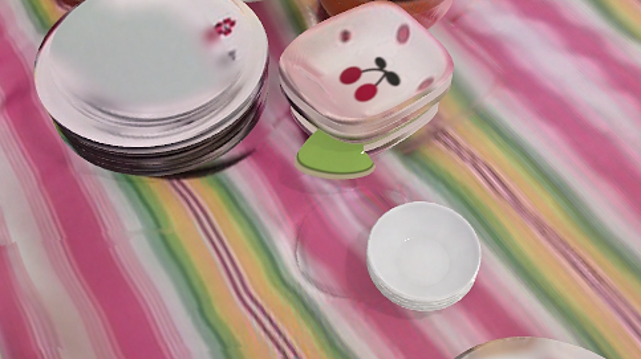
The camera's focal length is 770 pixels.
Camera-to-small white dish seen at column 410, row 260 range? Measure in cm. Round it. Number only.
54
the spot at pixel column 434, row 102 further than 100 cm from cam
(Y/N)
N
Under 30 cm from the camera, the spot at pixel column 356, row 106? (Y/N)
N
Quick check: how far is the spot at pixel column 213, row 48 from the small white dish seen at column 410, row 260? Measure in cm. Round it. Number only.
23
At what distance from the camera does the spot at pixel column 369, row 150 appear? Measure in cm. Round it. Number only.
58
